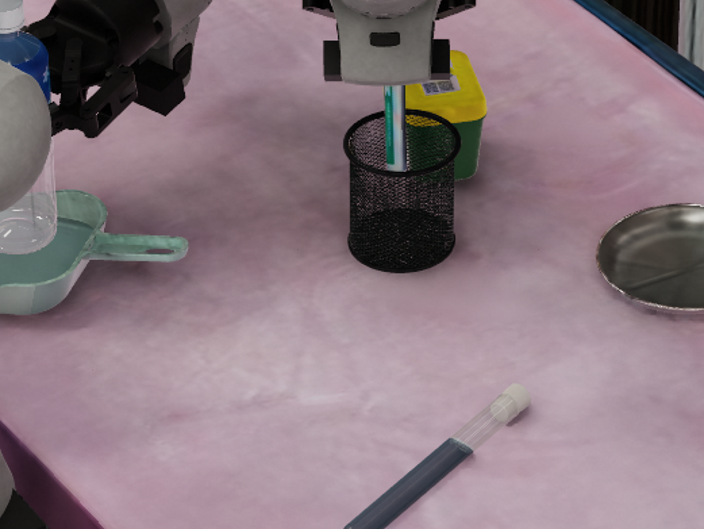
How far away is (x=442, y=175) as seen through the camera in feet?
10.065

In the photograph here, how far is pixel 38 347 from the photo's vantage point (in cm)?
303.9

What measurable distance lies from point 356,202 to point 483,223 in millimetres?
118

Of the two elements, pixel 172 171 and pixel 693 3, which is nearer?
pixel 172 171

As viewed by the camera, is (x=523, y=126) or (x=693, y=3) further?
(x=693, y=3)

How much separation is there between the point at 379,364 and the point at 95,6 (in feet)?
1.139

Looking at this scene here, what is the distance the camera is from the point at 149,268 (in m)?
3.117

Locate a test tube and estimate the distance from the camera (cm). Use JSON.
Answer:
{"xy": [389, 506], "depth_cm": 284.5}

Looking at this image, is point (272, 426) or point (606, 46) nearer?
point (272, 426)

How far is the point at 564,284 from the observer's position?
10.123 ft

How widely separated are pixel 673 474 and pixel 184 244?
1.409 ft

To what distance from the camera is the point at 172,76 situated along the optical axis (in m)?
3.122

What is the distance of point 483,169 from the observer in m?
3.215

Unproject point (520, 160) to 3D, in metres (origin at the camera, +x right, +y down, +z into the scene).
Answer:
(0.135, -0.083, 3.224)

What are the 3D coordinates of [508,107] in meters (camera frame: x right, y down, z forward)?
(0.127, -0.127, 3.287)

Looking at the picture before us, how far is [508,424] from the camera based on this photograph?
2947 millimetres

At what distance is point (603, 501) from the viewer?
9.421ft

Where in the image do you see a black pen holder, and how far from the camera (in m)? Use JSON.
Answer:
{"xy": [419, 245], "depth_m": 3.091}

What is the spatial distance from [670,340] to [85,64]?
486 mm
